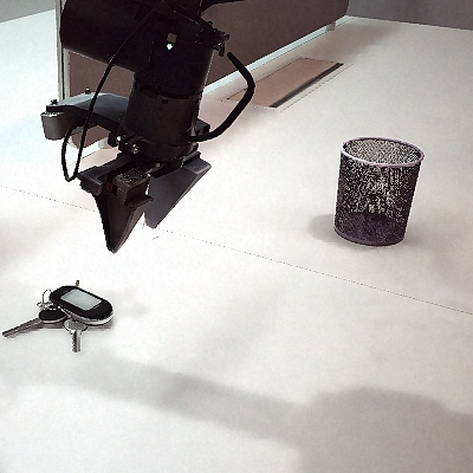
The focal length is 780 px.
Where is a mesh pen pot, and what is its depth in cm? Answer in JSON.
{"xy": [378, 234], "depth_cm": 87.0}
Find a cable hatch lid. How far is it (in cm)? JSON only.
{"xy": [277, 89], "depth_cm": 144.6}
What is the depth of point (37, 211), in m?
0.947
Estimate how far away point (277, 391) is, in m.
0.640
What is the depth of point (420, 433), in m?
0.598
